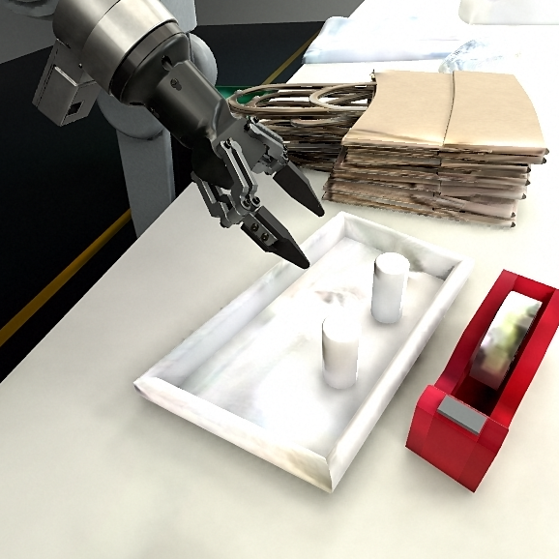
depth to the tote near (413, 95): 0.714 m
further back: point (367, 349) or the red tape dispenser near (456, 422): point (367, 349)
far object point (313, 272) vs point (65, 111): point (313, 272)
point (35, 465) distance from the red tape dispenser near (456, 422): 0.368 m
point (352, 284) distance to camera: 0.515 m
more remote of point (35, 465) and point (453, 132): point (453, 132)
point (281, 426) z distance from camera: 0.381 m
3D dist point (367, 349) to the tote near (413, 95): 0.513 m
